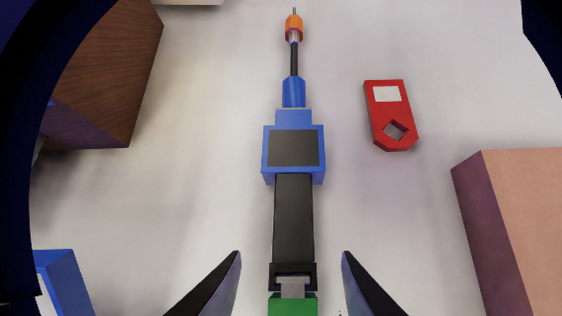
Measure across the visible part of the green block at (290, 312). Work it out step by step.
Actual size ≈ 2.6 cm
Edges: (267, 312), (318, 312)
Apparent size = 318 − 267 = 51 px
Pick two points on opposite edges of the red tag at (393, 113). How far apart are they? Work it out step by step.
Actual size ≈ 3.6 cm
Edges: (368, 118), (411, 111)
Apparent size = √((411 − 368)² + (118 − 111)²) = 44 px
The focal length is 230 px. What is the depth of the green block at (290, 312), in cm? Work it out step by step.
Distance from the camera = focal length × actual size / apparent size = 230 × 2.6 / 51 = 11.7 cm
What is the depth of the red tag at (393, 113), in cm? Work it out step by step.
Distance from the camera = focal length × actual size / apparent size = 230 × 3.6 / 44 = 18.8 cm
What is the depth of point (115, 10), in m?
0.18
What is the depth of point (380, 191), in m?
0.17
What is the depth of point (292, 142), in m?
0.16
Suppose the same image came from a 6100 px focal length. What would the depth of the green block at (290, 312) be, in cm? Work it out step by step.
Distance from the camera = focal length × actual size / apparent size = 6100 × 2.6 / 51 = 311.0 cm
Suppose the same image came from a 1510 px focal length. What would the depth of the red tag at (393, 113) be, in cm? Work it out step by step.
Distance from the camera = focal length × actual size / apparent size = 1510 × 3.6 / 44 = 123.5 cm
